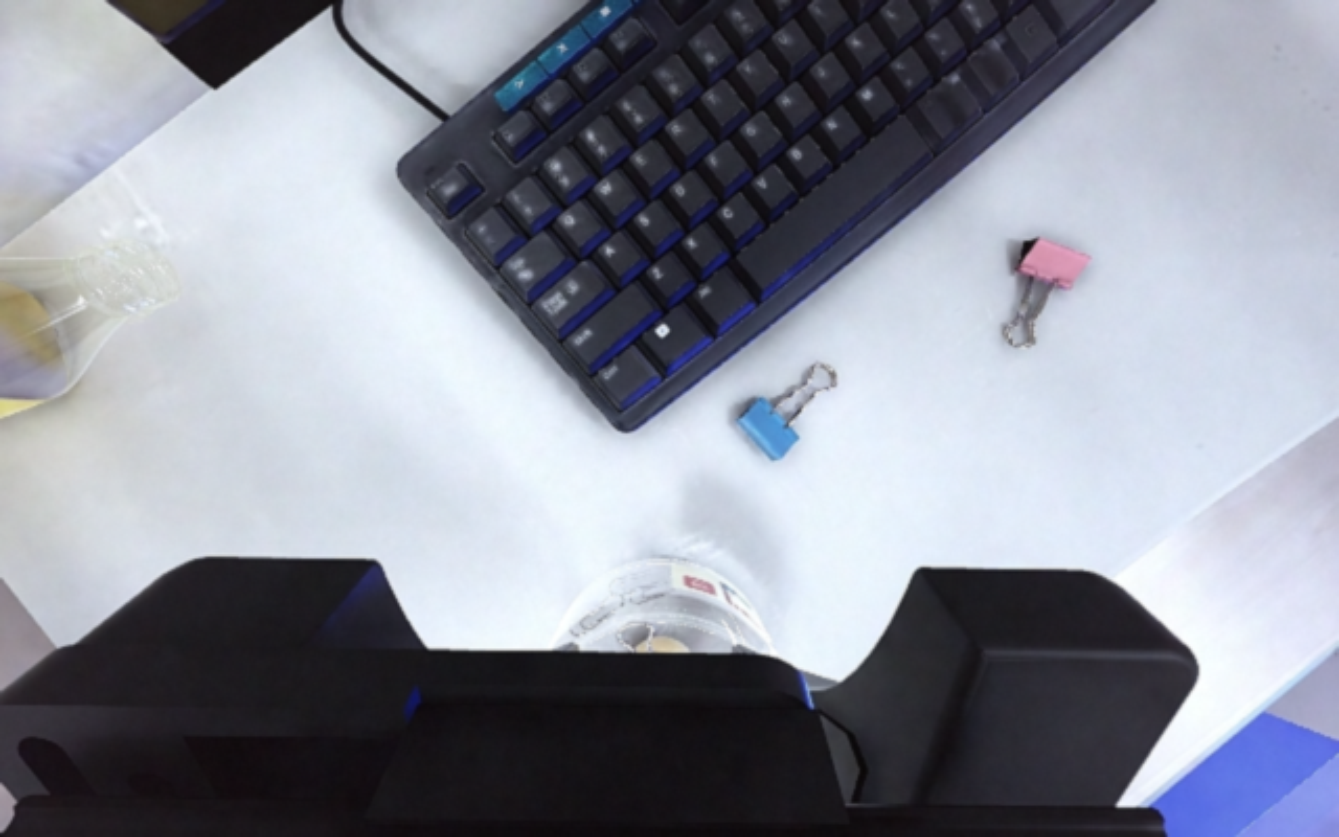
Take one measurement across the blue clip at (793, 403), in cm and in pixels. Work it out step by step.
Real size ≈ 5.0 cm
Edges: (755, 442), (830, 367)
Apparent size = √((830 − 755)² + (442 − 367)²) = 106 px
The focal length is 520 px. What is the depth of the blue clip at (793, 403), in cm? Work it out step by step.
Depth = focal length × real size / apparent size = 520 × 5.0 / 106 = 24.5 cm
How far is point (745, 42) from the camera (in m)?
0.21
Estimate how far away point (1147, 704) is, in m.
0.04
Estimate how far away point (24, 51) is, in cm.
20.1
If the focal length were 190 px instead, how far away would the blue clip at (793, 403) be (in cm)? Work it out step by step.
Depth = focal length × real size / apparent size = 190 × 5.0 / 106 = 9.0 cm
